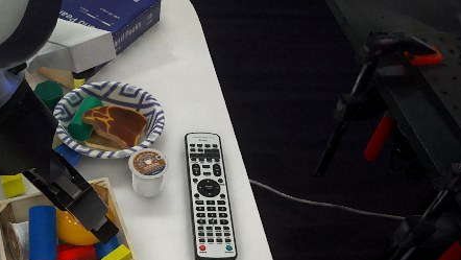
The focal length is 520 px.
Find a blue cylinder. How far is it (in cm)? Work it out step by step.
Position in the image: (41, 242)
Opposite edges: (28, 235), (57, 235)
Size in pixels = 57 − 28 = 29 px
Actual size ≈ 3.0 cm
Distance from the camera = focal length × actual size / size in pixels = 520 × 3.0 / 29 = 53.8 cm
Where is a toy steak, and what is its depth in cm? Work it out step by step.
Position in the image: (124, 122)
Opposite edges: (93, 108), (139, 135)
Size in pixels = √((139 − 93)² + (135 − 108)²) = 53 px
Actual size ≈ 7.2 cm
Distance from the camera = focal length × actual size / size in pixels = 520 × 7.2 / 53 = 70.6 cm
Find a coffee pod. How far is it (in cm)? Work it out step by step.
Position in the image: (151, 167)
Opposite edges: (148, 148), (148, 196)
Size in pixels = 196 − 148 = 48 px
Actual size ≈ 6.1 cm
Distance from the camera = focal length × actual size / size in pixels = 520 × 6.1 / 48 = 66.1 cm
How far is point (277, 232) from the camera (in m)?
1.59
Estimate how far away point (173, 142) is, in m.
0.74
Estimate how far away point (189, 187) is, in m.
0.66
